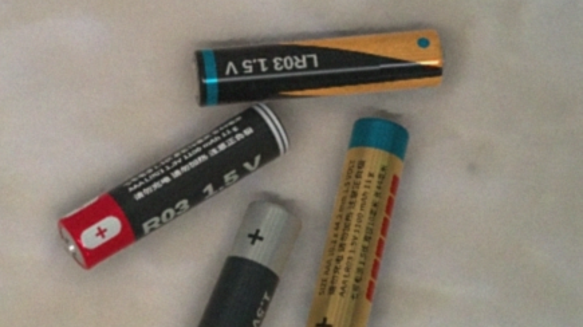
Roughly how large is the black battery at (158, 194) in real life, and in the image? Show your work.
Actual size ≈ 4.3 cm
Edge pixels: (64, 250), (281, 122)
Size in the image = √((281 - 64)² + (250 - 122)²) = 252 px
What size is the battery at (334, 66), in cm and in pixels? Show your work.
Actual size ≈ 4.4 cm
Edge pixels: (191, 79), (444, 57)
Size in the image = √((444 - 191)² + (79 - 57)²) = 254 px
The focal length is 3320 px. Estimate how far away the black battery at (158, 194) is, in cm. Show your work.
Distance = focal length · actual size / size in the image = 3320 · 4.3 / 252 = 56.7 cm
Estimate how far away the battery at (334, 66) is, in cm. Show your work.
Distance = focal length · actual size / size in the image = 3320 · 4.4 / 254 = 57.5 cm
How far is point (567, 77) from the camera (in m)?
0.585
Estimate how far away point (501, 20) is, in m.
0.588
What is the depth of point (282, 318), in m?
0.566
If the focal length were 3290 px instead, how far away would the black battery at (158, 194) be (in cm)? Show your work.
Distance = focal length · actual size / size in the image = 3290 · 4.3 / 252 = 56.1 cm
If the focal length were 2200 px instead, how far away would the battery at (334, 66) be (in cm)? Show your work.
Distance = focal length · actual size / size in the image = 2200 · 4.4 / 254 = 38.1 cm
